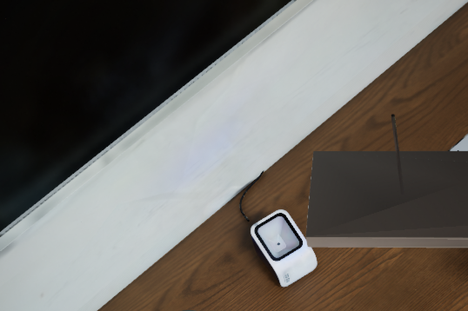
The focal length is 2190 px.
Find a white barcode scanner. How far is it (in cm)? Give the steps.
Position in the image: (285, 259)
Edge pixels: (263, 219), (301, 277)
Apparent span = sqrt((301 - 263)^2 + (277 - 219)^2) = 69 px
Real span ≈ 14.0 cm
Distance from the camera = focal length * real span / apparent span = 2190 * 14.0 / 69 = 444.3 cm
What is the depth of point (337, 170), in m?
2.349
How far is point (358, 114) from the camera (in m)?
4.593
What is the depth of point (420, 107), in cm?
458.4
